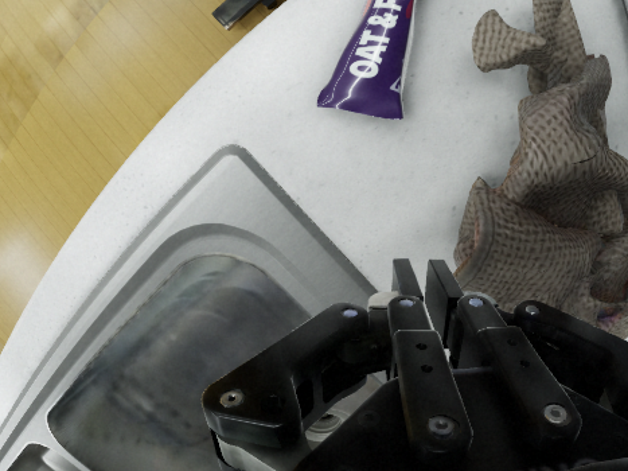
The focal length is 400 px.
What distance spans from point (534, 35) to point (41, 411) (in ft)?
1.744

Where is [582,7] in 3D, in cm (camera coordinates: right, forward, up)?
(17.5, 19.0, 15.7)

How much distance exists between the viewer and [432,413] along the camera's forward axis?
70 millimetres

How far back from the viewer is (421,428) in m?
0.067

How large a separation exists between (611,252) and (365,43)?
18.2 cm

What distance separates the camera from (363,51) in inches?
7.74

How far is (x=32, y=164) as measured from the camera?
112.0cm

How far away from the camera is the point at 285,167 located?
241 mm

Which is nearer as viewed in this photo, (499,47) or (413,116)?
(499,47)

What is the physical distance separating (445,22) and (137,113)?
3.500ft

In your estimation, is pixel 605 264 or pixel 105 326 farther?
pixel 105 326

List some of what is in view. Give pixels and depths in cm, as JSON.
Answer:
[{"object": "brown cloth", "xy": [558, 226], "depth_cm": 19.8}, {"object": "purple snack bar", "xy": [375, 45], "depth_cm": 19.3}]

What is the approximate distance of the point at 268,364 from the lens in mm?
94

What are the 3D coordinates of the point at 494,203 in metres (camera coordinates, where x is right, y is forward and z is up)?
(0.090, 0.184, 0.017)

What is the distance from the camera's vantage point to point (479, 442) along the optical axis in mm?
69

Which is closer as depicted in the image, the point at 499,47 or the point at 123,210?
the point at 499,47

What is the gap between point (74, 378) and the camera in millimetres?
314

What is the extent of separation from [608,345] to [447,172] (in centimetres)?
16.3
